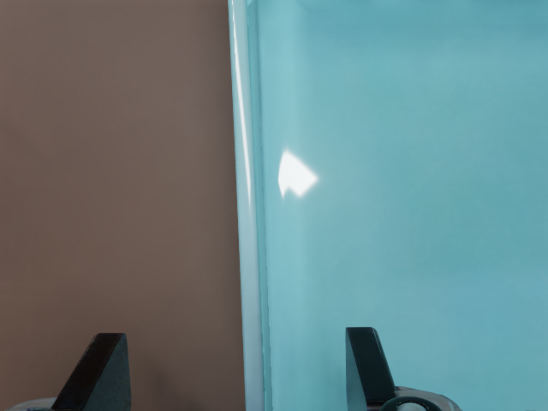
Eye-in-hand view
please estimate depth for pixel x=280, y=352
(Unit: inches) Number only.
9.0
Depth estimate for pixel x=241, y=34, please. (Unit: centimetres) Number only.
13.5
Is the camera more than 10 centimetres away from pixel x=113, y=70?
Yes.
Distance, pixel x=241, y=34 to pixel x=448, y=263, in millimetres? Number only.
134
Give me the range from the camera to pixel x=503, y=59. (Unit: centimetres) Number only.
24.1
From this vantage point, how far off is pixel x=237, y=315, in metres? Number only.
0.233
